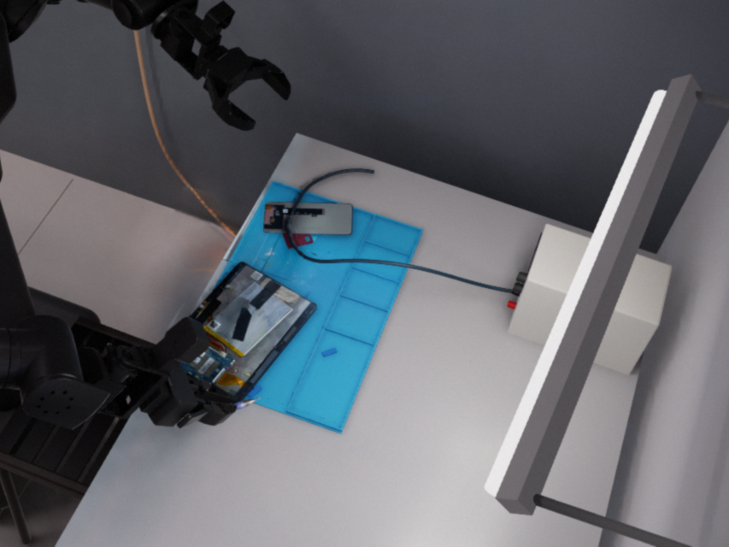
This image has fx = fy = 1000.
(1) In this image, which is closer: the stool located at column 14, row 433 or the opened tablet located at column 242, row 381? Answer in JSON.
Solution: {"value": "opened tablet"}
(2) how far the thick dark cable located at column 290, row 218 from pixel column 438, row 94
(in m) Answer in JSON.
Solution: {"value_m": 0.55}
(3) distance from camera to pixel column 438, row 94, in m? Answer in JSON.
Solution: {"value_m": 2.18}
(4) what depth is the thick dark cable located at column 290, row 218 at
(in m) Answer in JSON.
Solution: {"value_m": 1.82}
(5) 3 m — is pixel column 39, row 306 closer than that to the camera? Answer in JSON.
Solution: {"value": true}
